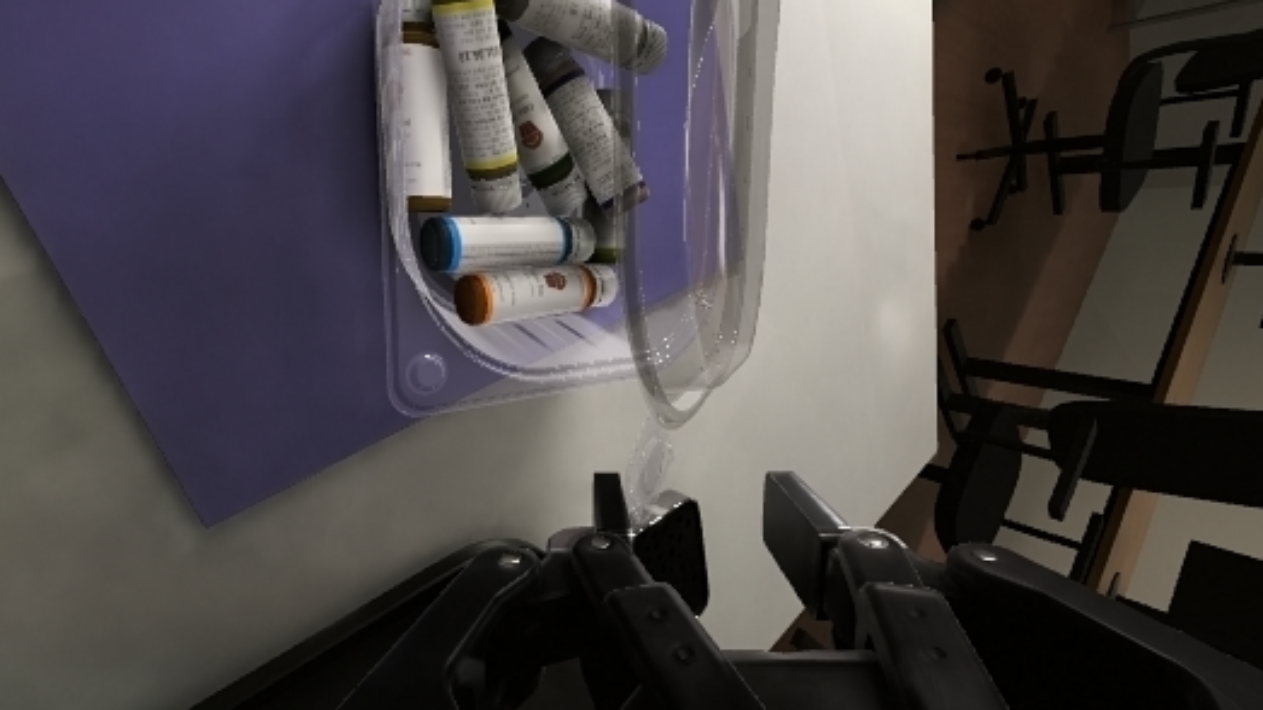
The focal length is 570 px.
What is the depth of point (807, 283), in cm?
43.4
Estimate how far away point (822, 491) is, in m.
0.502
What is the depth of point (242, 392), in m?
0.206
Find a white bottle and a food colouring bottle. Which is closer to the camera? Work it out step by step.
White bottle: pixel (527, 6), depth ≈ 20.4 cm
Food colouring bottle: pixel (551, 242), depth ≈ 24.7 cm
Comparison: 20.4 < 24.7
Closer: white bottle
